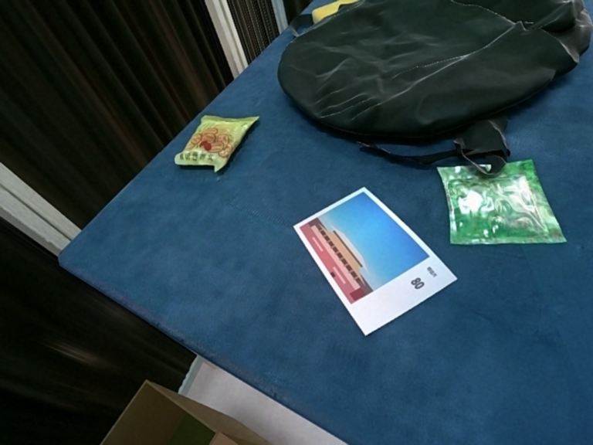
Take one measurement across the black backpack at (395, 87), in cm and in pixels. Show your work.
Real size ≈ 31.7 cm
Opposite edges: (281, 87), (544, 87)
Apparent size = 544 - 281 = 263 px
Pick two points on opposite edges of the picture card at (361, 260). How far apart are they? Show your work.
Real size ≈ 9.5 cm
Opposite edges: (329, 282), (410, 229)
Apparent size = sqrt((410 - 329)^2 + (282 - 229)^2) = 97 px
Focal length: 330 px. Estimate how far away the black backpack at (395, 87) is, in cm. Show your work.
Depth = focal length * real size / apparent size = 330 * 31.7 / 263 = 39.8 cm
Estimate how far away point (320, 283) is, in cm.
30.8
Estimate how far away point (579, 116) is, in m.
0.362
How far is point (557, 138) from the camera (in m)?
0.350
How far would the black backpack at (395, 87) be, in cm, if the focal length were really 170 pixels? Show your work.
Depth = focal length * real size / apparent size = 170 * 31.7 / 263 = 20.5 cm
